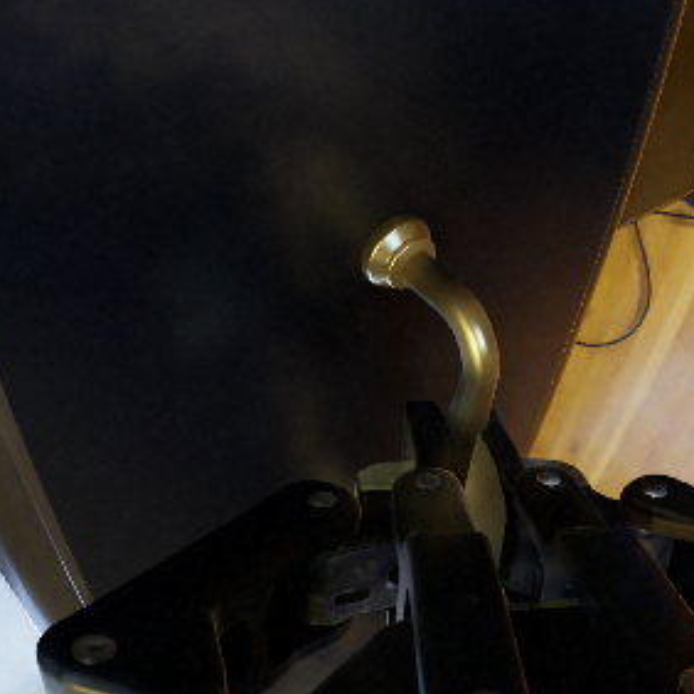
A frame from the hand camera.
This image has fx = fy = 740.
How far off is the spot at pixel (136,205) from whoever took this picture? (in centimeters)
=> 10.7
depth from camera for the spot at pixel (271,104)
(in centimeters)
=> 11.1
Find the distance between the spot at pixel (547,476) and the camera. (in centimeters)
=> 12.5
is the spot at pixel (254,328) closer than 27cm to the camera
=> Yes.
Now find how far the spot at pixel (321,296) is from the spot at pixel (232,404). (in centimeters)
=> 2.9
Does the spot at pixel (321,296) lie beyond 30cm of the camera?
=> No.
